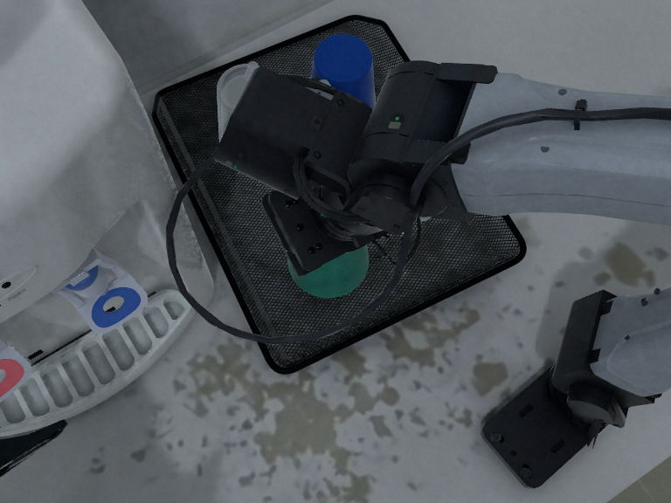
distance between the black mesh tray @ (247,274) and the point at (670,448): 16.7 in
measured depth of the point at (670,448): 27.5 in
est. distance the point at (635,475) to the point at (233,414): 14.5 in
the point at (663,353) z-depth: 19.6 in
